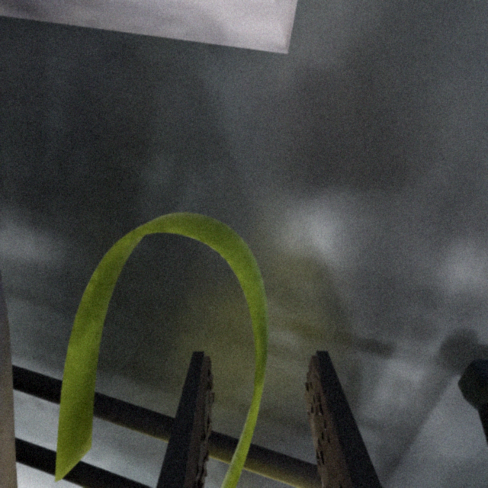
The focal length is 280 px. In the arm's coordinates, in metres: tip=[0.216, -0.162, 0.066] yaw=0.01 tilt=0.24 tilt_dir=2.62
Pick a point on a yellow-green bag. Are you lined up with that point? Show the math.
Yellow-green bag: at (183, 223)
Where the gripper would land: (265, 343)
Gap right in the picture ≈ -0.031 m
Gap up in the picture ≈ 0.056 m
Picture right, in the arm's axes = (cos(yaw), sin(yaw)) = (cos(0.01), sin(0.01)) = (1.000, 0.010)
Picture up, in the arm's axes = (-sin(yaw), cos(yaw)) = (-0.010, 1.000)
Move = gap right × picture right + gap up × picture up = -0.031 × (1.000, 0.010) + 0.056 × (-0.010, 1.000) = (-0.032, 0.056) m
Goal = tip + move = (0.216, -0.162) + (-0.032, 0.056) = (0.184, -0.106) m
Length of the move = √((-0.032)² + 0.056²) = 0.064 m
Lined up (within 0.02 m)? 0.064 ≥ 0.02, so no
